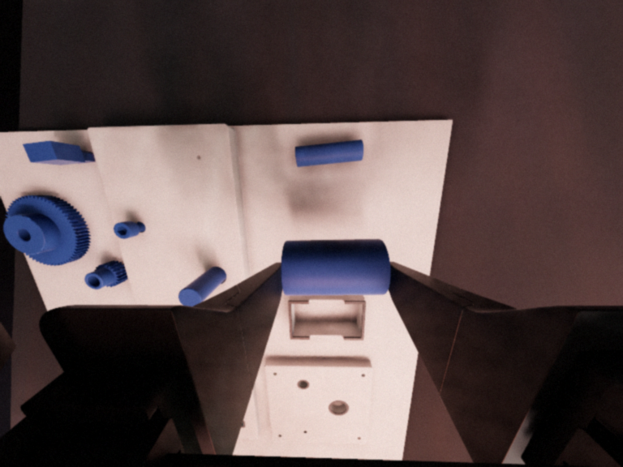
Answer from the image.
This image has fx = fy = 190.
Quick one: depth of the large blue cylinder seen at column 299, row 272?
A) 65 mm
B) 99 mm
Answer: B) 99 mm
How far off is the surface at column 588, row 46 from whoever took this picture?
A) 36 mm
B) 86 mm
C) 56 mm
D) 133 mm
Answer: D) 133 mm
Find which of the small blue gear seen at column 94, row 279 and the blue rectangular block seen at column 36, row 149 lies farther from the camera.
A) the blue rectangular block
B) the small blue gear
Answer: B) the small blue gear
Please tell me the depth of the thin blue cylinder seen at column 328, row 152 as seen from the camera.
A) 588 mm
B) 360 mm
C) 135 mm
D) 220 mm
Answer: C) 135 mm
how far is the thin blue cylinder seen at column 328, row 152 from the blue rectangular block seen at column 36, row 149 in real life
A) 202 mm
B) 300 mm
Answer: A) 202 mm
